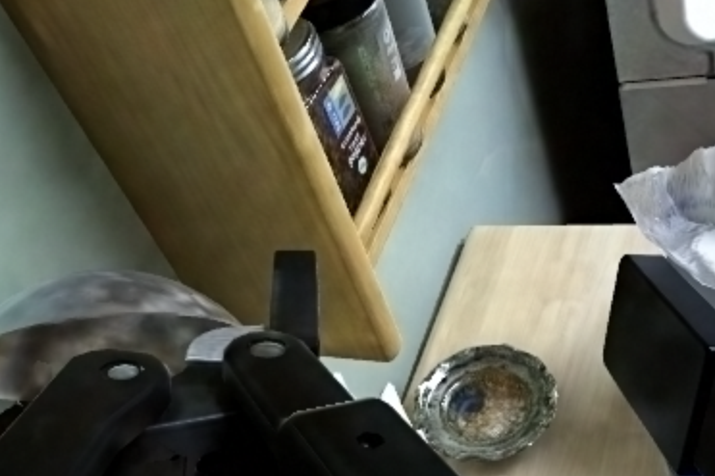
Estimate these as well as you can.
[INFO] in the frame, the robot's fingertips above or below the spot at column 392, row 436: above
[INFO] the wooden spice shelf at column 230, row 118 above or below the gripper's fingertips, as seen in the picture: above
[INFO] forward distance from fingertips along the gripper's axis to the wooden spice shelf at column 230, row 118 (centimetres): 18.8
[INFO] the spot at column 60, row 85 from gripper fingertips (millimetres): 245
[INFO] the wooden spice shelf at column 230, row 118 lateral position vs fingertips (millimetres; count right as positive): -50
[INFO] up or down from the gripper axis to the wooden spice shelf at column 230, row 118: down
